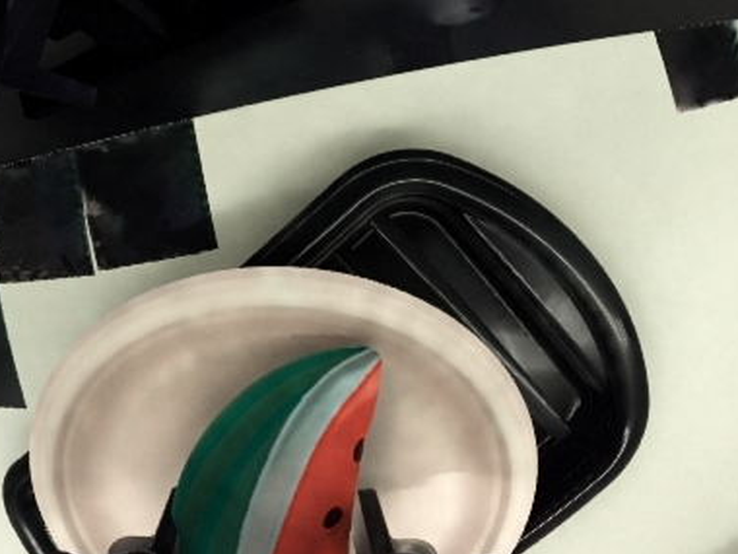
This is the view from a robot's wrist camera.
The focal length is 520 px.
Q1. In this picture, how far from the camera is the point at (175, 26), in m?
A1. 0.790m

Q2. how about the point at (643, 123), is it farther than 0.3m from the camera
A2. nope

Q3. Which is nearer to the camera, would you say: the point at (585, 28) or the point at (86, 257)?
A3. the point at (86, 257)

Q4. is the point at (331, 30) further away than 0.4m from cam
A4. yep

